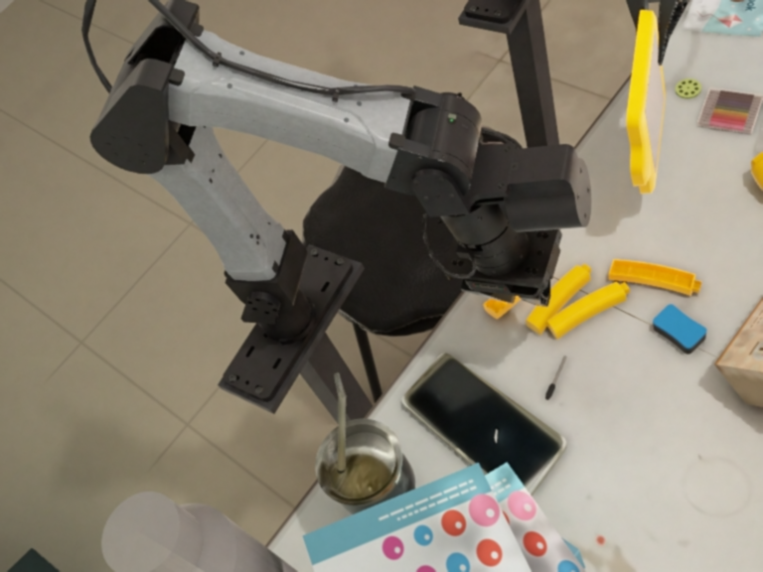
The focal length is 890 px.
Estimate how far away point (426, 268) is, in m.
1.295
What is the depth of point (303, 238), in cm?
140.8
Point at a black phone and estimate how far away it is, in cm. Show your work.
Position in the image: (484, 409)
Edge pixels: (418, 378), (548, 473)
Size in pixels = sqrt((548 - 418)^2 + (473 - 378)^2) = 161 px
Real size: about 17.5 cm
Depth = focal length * real size / size in pixels = 890 * 17.5 / 161 = 96.7 cm
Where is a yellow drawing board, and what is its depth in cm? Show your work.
Position in the image: (639, 124)
Edge pixels: (637, 185), (655, 17)
Size in pixels = sqrt((655 - 637)^2 + (185 - 17)^2) = 169 px
Real size: about 16.5 cm
Depth = focal length * real size / size in pixels = 890 * 16.5 / 169 = 86.9 cm
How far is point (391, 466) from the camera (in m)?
0.834
